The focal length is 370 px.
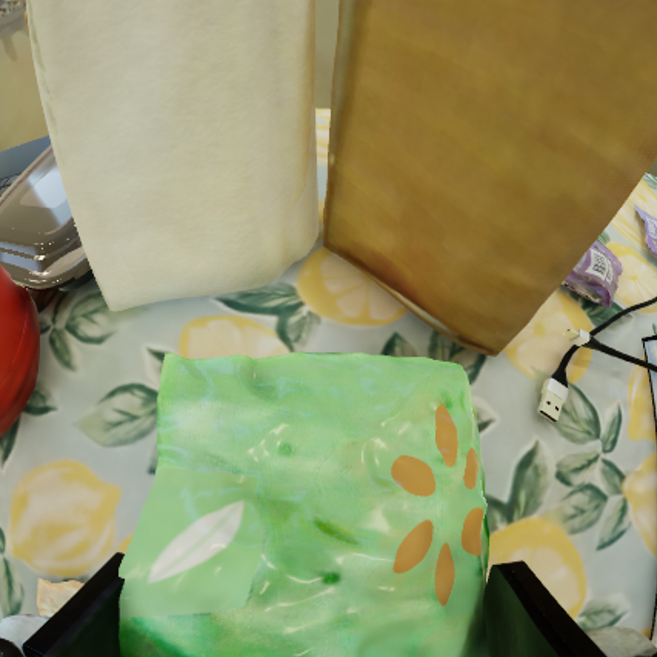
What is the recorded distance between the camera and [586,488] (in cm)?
14.5

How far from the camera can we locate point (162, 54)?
80 millimetres

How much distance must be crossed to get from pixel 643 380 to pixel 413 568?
22.0 cm

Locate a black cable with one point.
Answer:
(551, 403)

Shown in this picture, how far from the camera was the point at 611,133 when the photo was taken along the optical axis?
0.219 ft

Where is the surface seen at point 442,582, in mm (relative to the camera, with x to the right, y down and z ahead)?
(23, 52, 60)

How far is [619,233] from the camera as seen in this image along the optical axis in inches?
9.55

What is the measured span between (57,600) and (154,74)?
21.9 cm

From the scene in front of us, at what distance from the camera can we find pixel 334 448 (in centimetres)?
7.6

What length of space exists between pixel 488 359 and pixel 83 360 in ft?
0.75

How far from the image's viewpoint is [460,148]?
10.7 centimetres

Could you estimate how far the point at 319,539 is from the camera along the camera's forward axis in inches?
2.46

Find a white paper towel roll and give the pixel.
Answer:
(205, 105)

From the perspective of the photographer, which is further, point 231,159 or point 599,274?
point 599,274

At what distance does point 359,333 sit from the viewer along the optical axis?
19.3 cm

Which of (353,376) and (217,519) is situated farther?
(353,376)

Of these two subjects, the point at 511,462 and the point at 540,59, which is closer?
the point at 540,59

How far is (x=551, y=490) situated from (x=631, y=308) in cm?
14.5

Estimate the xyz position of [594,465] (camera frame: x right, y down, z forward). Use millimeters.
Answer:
(143, 74, 151)
